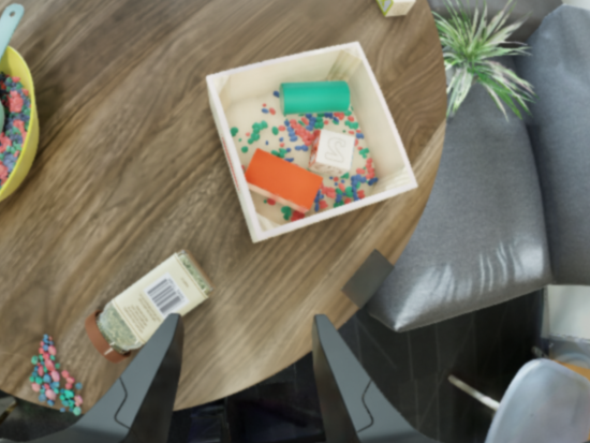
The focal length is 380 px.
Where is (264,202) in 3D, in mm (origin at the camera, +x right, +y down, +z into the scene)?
(-26, -16, 321)

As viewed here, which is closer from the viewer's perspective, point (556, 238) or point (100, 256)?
point (100, 256)

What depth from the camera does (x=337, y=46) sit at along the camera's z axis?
288 mm

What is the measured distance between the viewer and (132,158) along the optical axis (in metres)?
0.313

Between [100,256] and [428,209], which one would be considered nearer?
[100,256]

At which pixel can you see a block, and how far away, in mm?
(335, 147), 307 mm

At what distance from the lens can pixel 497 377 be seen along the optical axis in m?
1.489

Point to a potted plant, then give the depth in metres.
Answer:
[463,74], 0.913 metres

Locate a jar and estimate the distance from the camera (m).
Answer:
(148, 310), 0.264 m

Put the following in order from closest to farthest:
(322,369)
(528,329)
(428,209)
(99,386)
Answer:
1. (322,369)
2. (99,386)
3. (428,209)
4. (528,329)

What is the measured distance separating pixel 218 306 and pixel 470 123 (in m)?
1.047

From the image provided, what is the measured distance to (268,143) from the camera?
0.328 meters

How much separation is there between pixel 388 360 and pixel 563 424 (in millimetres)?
778

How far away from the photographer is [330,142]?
1.006ft

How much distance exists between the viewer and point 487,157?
1.070 m

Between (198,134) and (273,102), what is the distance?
7.4 centimetres

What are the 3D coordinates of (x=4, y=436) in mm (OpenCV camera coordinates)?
(-1239, 979, 1114)

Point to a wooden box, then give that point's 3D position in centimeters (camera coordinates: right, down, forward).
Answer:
(232, 89), at (-5.2, -11.1, 29.9)

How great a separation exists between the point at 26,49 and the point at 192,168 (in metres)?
0.241

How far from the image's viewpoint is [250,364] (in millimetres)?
315

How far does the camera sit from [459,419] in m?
1.443
